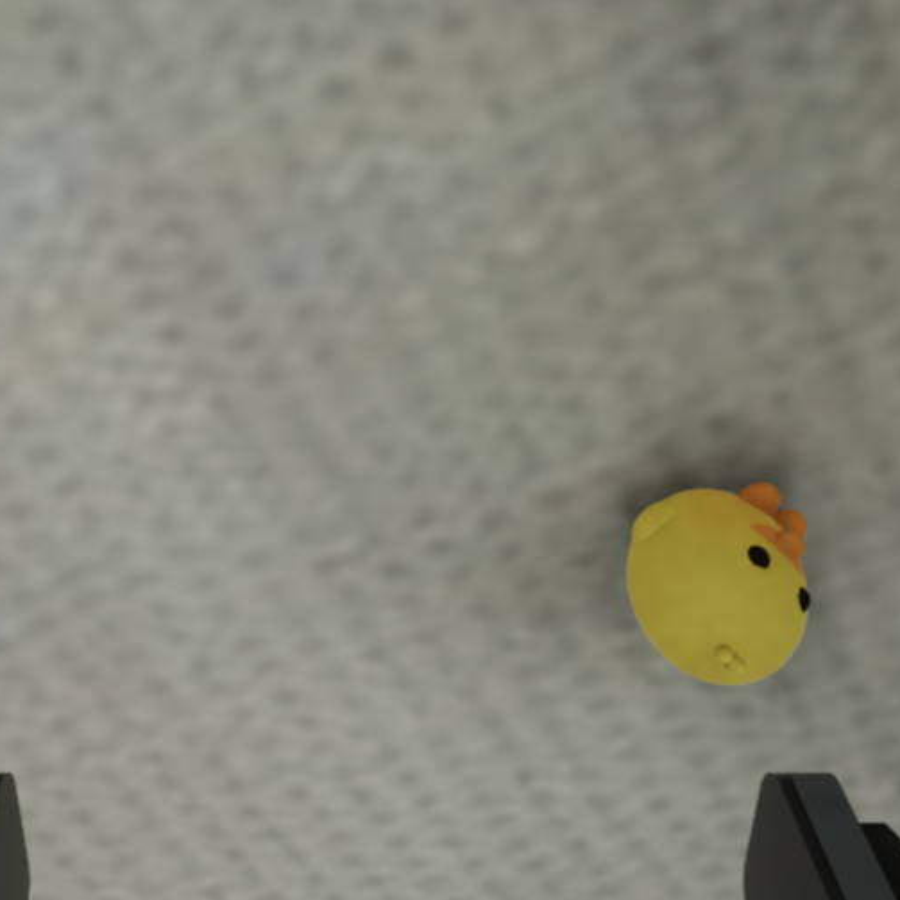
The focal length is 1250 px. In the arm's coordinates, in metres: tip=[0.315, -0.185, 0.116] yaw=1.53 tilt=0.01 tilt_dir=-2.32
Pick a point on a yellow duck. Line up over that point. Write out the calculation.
Yellow duck: at (707, 555)
Where the gripper would land: (375, 432)
Offset right in the image ≈ 0.056 m
Offset up in the image ≈ -0.008 m
Image right, in the arm's axes = (cos(yaw), sin(yaw)) = (cos(1.53), sin(1.53)) = (0.041, 0.999)
Image up, in the arm's axes = (-sin(yaw), cos(yaw)) = (-0.999, 0.041)
Move = offset right · image right + offset up · image up = 0.056 · (0.041, 0.999) + (-0.008) · (-0.999, 0.041) = (0.010, 0.056) m
New position = tip + move = (0.315, -0.185) + (0.010, 0.056) = (0.325, -0.129) m
Distance to move = √(0.010² + 0.056²) = 0.057 m
Lined up to begin with (within 0.02 m)? 0.057 ≥ 0.02, so no
